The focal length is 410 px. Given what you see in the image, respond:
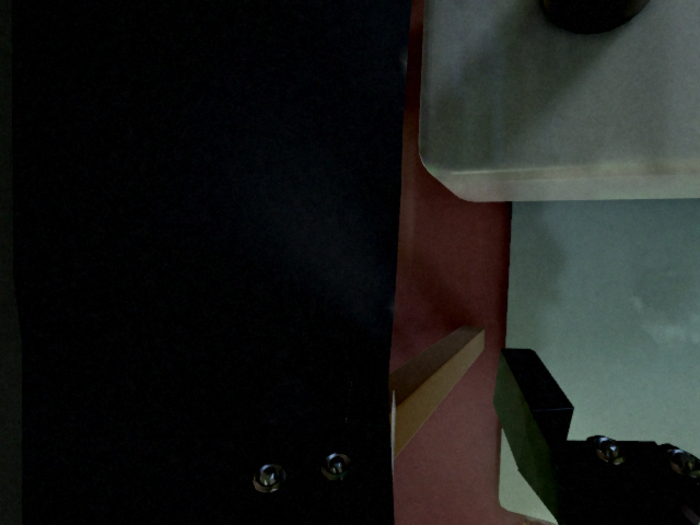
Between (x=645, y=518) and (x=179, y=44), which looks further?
(x=179, y=44)

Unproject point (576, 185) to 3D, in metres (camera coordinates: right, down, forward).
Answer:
(0.315, -0.107, 0.550)

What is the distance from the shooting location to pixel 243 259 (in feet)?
0.27

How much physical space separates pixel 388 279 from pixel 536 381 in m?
0.04

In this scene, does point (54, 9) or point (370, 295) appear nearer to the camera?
point (54, 9)

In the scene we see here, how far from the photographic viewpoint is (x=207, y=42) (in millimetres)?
77

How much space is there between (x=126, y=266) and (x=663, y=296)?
80.5 cm

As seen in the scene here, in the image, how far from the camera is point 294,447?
0.09 metres

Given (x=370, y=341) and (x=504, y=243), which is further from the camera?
(x=504, y=243)

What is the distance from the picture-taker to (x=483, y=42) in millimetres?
549

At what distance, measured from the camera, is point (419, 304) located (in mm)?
846

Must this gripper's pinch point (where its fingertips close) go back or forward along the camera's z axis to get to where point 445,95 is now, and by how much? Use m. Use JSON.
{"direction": "forward", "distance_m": 0.479}

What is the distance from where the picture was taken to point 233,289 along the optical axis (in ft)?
0.27

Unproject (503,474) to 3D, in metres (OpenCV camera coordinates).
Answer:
(0.290, 0.399, 0.756)

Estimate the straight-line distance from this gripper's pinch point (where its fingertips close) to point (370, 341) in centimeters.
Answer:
1.9

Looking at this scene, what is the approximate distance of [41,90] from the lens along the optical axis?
0.07m

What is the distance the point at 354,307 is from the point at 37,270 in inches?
2.24

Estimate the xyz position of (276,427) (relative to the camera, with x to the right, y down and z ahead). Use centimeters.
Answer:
(-1.5, 3.4, 8.5)

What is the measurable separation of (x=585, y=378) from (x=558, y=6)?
58.3 centimetres

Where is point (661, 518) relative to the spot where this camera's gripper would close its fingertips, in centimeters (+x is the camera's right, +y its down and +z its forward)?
(2.0, 0.6, -4.0)

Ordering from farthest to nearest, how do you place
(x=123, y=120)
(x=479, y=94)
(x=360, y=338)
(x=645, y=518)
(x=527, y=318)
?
(x=527, y=318) → (x=479, y=94) → (x=360, y=338) → (x=123, y=120) → (x=645, y=518)

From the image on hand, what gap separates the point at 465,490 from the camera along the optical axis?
79.6 cm

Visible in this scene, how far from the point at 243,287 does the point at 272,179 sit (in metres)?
0.02

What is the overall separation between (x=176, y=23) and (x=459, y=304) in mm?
786

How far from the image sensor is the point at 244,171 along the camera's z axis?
0.08m

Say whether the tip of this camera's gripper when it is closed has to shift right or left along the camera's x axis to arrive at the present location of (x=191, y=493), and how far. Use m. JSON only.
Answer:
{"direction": "left", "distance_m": 0.050}

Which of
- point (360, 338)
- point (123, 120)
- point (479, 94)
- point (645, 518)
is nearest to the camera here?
point (645, 518)
